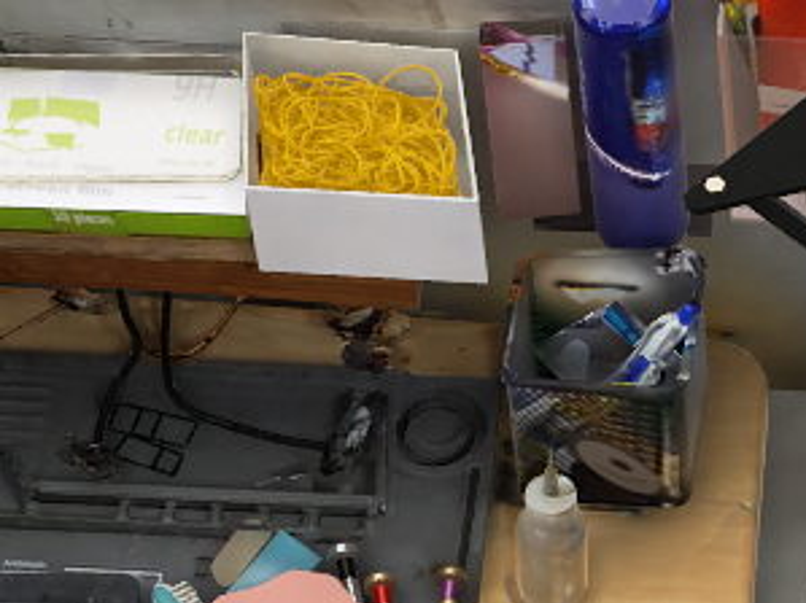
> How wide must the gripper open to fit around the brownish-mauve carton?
3 cm
